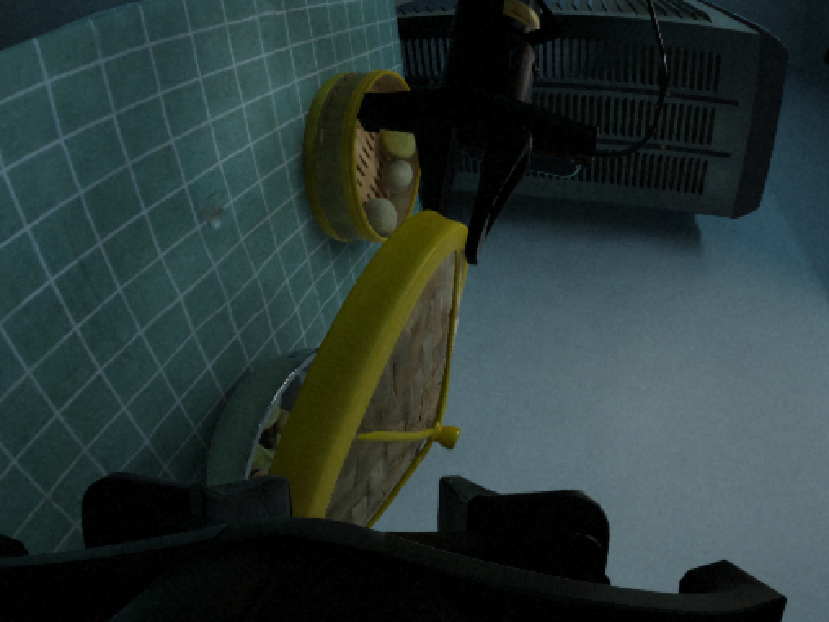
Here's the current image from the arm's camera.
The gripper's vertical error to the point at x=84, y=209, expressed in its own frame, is thirteen centimetres up.
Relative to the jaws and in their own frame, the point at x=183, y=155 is seventeen centimetres left, nineteen centimetres up and twenty centimetres forward.
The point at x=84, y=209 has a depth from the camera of twenty-seven centimetres.
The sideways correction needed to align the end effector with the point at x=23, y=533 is twenty-five centimetres left.
